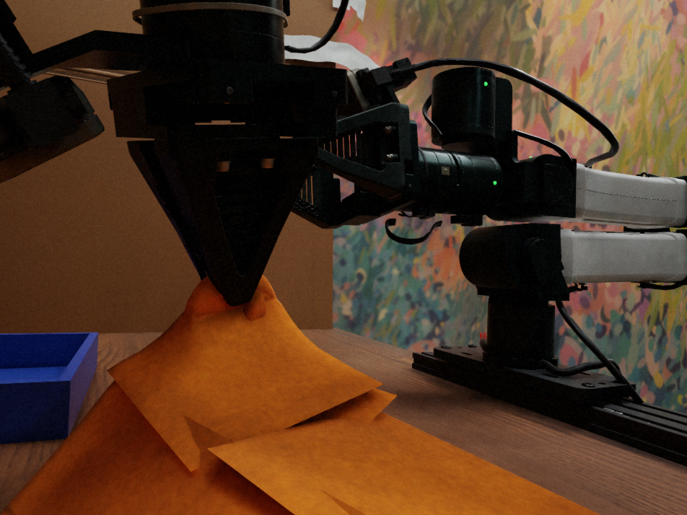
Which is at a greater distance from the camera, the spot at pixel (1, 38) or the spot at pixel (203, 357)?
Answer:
The spot at pixel (203, 357) is the more distant one.
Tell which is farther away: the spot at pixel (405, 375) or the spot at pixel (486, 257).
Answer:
My answer is the spot at pixel (405, 375).
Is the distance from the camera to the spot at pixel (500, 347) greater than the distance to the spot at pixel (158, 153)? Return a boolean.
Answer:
true
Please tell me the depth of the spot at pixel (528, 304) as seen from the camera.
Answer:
About 46.7 cm.
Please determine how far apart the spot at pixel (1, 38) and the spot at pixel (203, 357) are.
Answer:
Roughly 13.1 cm in a straight line.
